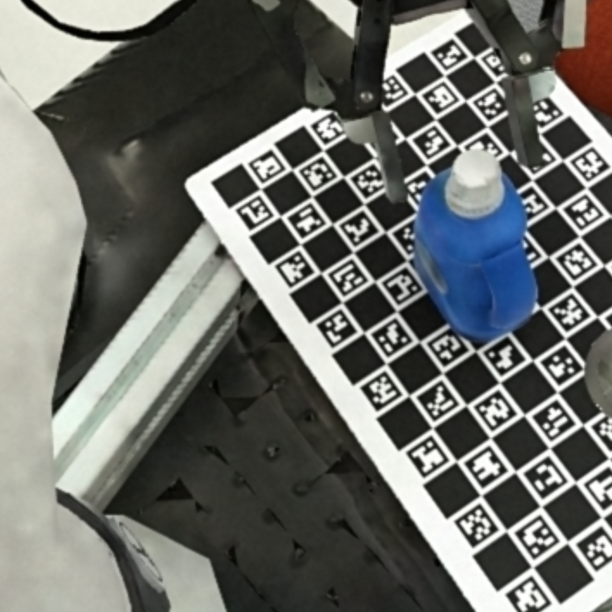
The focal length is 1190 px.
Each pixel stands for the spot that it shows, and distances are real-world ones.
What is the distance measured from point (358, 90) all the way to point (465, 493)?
21.2cm

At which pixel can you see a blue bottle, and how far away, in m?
(476,282), 0.547 m

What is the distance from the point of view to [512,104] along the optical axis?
481 mm

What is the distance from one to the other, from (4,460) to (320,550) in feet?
1.231

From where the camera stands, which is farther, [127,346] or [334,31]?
[334,31]

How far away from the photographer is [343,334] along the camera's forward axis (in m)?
0.609

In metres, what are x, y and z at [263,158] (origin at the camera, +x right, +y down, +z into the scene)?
(-0.023, -0.081, 0.650)

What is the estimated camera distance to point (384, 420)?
0.590m

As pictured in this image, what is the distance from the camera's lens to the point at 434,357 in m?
0.600

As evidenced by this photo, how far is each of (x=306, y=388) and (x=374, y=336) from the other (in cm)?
6.4

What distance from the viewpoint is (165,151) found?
72.9 centimetres

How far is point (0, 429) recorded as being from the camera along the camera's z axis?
25.7 cm

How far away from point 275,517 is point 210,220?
6.36 inches

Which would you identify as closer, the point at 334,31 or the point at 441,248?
the point at 441,248

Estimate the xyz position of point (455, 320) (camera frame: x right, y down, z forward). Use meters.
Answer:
(0.073, 0.007, 0.579)

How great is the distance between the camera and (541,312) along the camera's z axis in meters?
0.603

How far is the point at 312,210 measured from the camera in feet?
2.086
